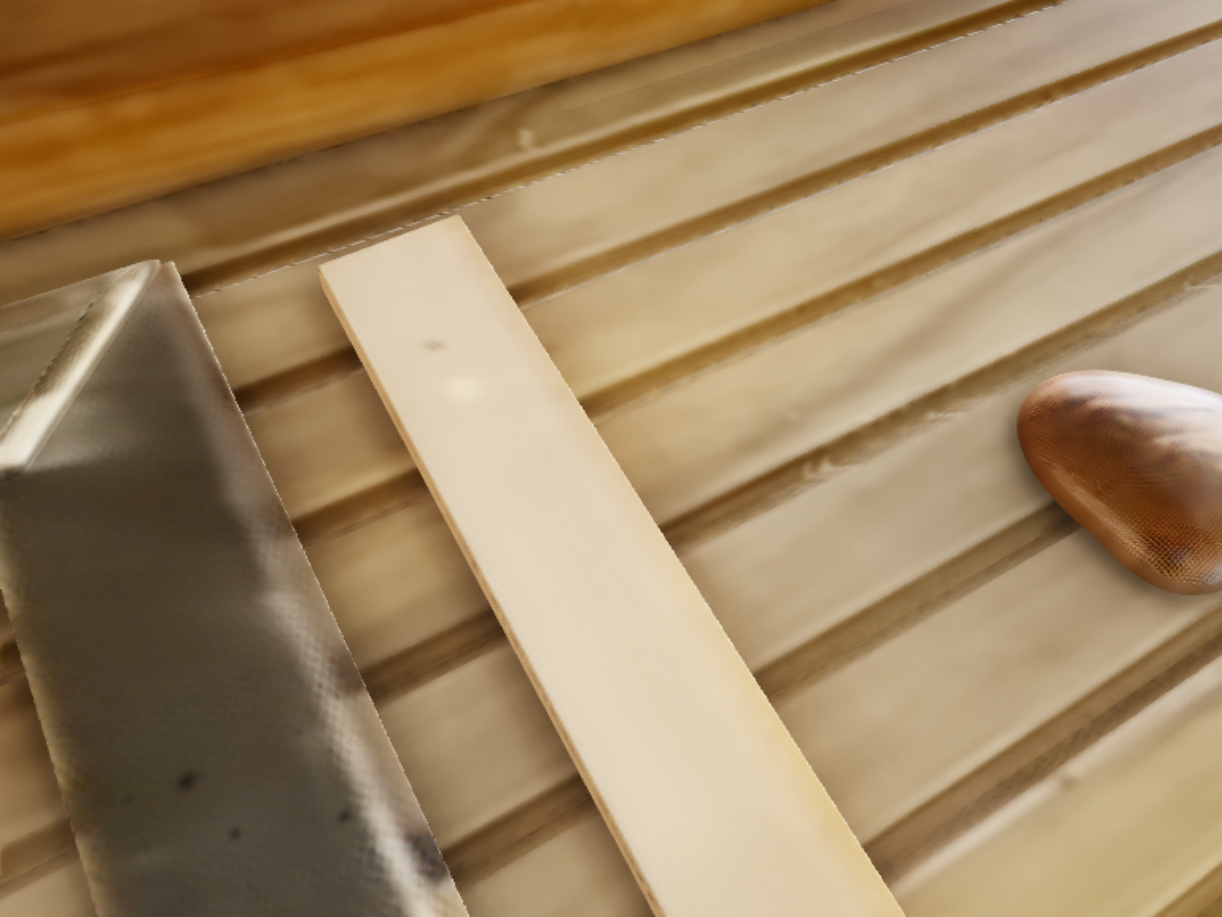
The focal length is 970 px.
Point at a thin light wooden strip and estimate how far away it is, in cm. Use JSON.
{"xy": [460, 386], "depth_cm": 17.4}
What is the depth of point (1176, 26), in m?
0.263
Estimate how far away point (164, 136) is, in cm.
19.0
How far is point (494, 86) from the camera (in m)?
0.220
